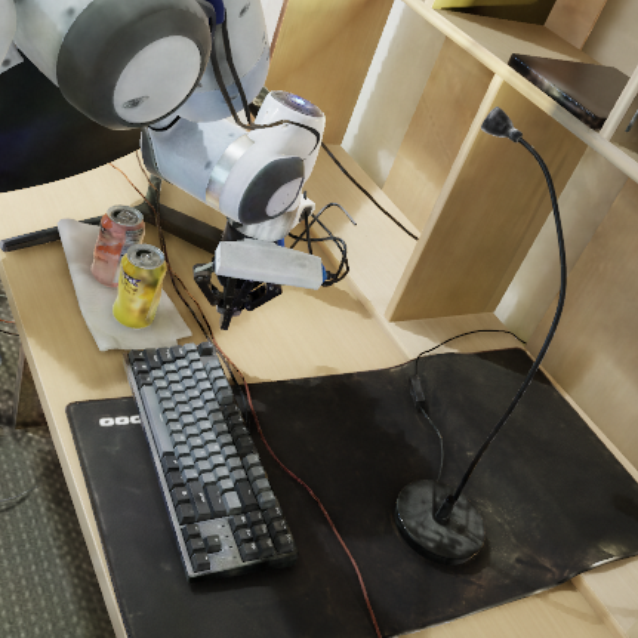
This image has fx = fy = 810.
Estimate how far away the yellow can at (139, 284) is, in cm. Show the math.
True span: about 12.6 cm
Edge pixels: (130, 328), (148, 244)
Span in the image = sqrt((148 - 130)^2 + (328 - 244)^2) = 86 px
Depth = focal length * true span / span in the image = 810 * 12.6 / 86 = 118.7 cm
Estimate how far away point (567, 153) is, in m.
1.287
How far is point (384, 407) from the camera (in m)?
1.219
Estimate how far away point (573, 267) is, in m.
1.335
